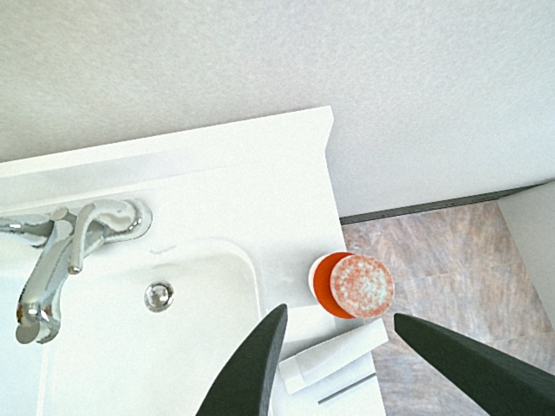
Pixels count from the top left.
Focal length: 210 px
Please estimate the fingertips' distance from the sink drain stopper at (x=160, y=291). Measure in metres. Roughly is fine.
0.36
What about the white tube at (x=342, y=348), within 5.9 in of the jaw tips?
yep
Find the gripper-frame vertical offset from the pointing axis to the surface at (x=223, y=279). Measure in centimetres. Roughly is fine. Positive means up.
-6
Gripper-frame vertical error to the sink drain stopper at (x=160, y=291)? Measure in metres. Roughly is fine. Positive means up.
-0.08
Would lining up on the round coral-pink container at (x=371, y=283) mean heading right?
yep
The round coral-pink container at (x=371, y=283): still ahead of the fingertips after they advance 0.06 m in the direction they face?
nope
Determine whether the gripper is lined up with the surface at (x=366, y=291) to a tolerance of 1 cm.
nope
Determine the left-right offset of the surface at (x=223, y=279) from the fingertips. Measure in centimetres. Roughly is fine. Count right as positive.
-15
